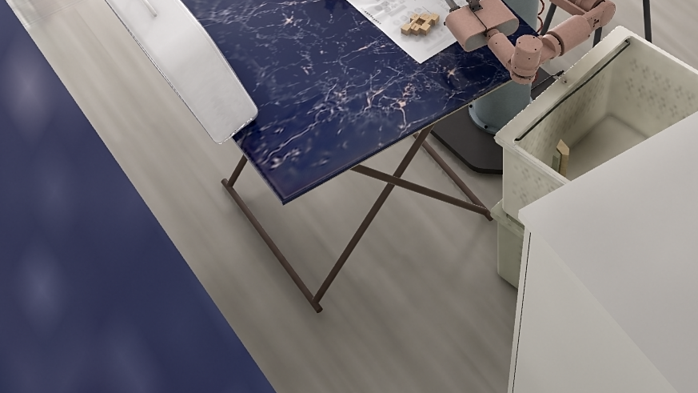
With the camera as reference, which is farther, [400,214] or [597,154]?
[400,214]

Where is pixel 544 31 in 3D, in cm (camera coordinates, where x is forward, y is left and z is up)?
(385.1, -64.6, 54.6)

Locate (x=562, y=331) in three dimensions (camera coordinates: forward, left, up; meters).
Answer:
(2.241, -0.409, -0.259)

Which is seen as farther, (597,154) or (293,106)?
(597,154)

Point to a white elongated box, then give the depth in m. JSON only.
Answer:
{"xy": [203, 60], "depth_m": 2.559}

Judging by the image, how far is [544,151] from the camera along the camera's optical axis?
124.64 inches

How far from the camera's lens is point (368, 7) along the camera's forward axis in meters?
3.056

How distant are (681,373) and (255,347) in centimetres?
165.1

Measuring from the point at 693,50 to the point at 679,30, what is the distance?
0.101 m

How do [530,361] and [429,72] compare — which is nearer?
[530,361]

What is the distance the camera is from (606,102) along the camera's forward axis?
10.847 feet

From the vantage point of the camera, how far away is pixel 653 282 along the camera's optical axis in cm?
202.3

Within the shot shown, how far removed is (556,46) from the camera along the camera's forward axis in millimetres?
2672

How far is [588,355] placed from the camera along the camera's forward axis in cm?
218.1

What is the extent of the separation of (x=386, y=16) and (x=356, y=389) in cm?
102.8

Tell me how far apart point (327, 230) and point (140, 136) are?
735 millimetres

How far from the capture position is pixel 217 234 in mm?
3588

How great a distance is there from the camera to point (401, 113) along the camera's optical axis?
2.838 m
